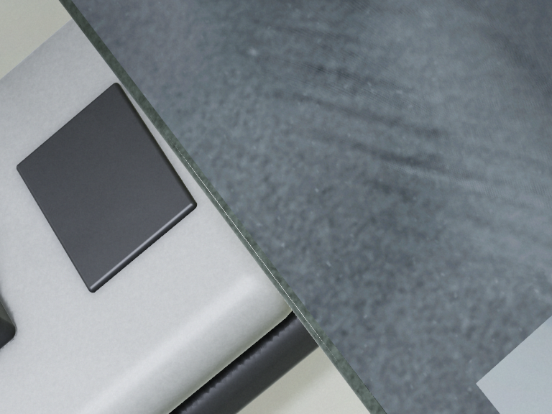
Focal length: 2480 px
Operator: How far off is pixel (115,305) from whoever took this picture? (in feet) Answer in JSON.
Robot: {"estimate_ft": 8.6}
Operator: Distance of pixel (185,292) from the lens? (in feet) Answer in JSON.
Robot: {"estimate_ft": 8.5}
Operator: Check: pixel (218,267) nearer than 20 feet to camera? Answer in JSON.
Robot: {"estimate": true}
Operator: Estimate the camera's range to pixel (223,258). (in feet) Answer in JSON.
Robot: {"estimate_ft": 8.5}
